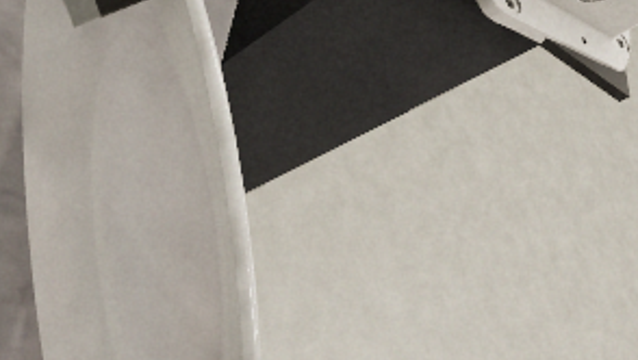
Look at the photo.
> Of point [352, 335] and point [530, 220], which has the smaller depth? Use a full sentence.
When point [352, 335] and point [530, 220] are compared by distance to the camera, the closer is point [352, 335].
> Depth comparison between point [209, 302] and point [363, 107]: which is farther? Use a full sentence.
Given point [209, 302] and point [363, 107], the farther one from the lens is point [363, 107].
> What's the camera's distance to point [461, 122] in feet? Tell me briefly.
Along the camera's viewing axis, point [461, 122] is 6.4 feet out.
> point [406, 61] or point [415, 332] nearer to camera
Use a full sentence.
Between point [415, 332] and point [406, 61], the nearer to the camera turns out to be point [406, 61].
